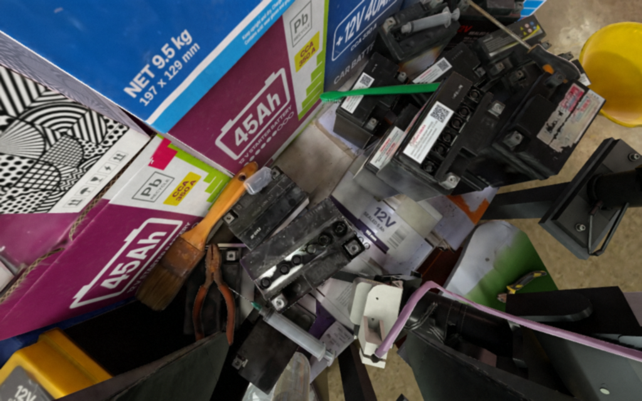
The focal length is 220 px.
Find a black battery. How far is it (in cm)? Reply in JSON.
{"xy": [288, 250], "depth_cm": 22.0}
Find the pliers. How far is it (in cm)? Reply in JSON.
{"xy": [214, 263], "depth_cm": 29.1}
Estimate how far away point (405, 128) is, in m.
0.308
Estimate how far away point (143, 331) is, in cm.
26.2
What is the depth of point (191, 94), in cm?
15.8
